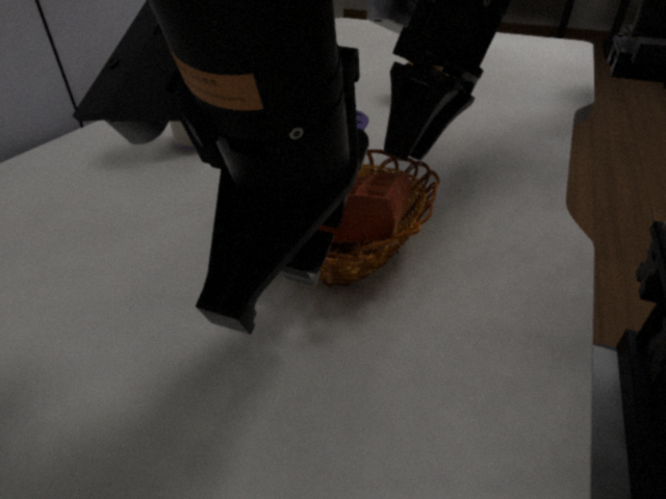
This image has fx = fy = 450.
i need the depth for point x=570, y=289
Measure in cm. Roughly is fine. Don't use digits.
Thirty-four centimetres
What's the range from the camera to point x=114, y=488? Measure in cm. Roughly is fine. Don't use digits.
Twenty-two centimetres
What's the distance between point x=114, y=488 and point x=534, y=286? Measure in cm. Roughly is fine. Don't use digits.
Thirty centimetres
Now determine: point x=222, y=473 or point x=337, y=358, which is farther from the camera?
Point x=337, y=358
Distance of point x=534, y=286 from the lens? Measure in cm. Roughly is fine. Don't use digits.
Thirty-four centimetres
